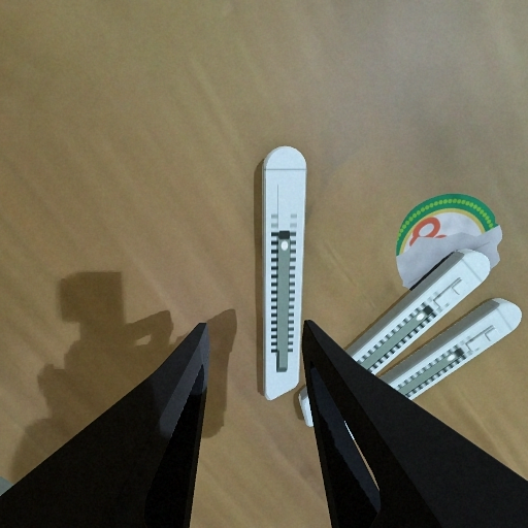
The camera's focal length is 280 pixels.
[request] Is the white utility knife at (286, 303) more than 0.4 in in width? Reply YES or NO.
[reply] YES.
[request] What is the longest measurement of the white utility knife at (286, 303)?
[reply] Approximately 5.8 in.
